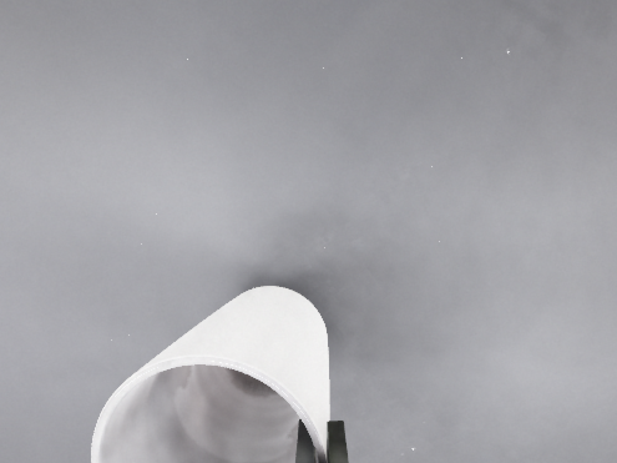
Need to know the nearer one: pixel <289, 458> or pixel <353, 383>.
It looks like pixel <289, 458> is nearer.
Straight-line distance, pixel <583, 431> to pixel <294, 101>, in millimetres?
Approximately 292 mm.
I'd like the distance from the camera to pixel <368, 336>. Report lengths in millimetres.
306 mm, roughly.
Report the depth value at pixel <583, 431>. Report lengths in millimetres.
Somewhere near 302 mm.
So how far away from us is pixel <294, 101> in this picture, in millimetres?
That's 289 mm.
